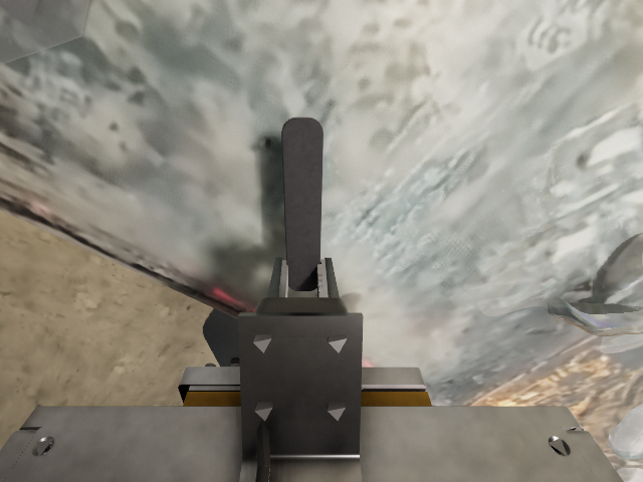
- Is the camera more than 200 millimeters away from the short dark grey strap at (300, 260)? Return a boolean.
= false
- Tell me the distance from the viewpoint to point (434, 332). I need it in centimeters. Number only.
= 27.8
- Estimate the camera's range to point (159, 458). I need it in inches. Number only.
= 3.1
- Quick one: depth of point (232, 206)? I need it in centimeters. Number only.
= 21.1
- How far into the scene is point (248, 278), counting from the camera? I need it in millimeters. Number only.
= 242
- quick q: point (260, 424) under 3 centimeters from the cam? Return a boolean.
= false
